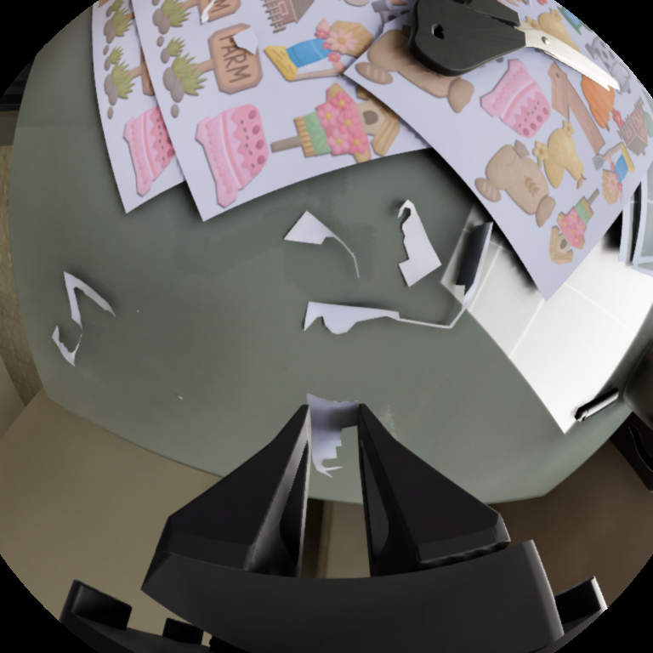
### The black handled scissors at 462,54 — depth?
69 millimetres

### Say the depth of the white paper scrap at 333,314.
156 millimetres

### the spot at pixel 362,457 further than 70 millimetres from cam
yes

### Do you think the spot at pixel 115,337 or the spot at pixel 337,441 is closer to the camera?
the spot at pixel 337,441

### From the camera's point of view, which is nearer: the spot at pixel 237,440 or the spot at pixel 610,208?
the spot at pixel 610,208

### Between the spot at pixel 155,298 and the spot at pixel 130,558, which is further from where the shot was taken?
the spot at pixel 130,558

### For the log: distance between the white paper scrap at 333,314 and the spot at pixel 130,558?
877 millimetres

